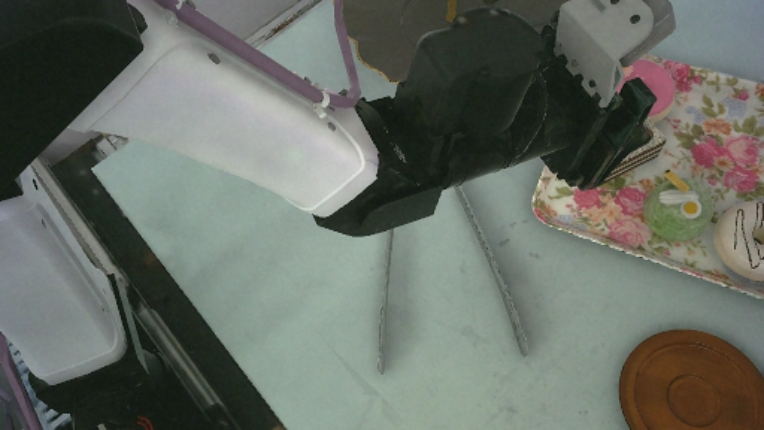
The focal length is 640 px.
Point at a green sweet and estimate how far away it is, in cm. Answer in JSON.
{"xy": [684, 221], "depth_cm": 54.5}
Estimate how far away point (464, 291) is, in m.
0.569
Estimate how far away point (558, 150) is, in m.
0.477
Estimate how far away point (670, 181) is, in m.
0.544
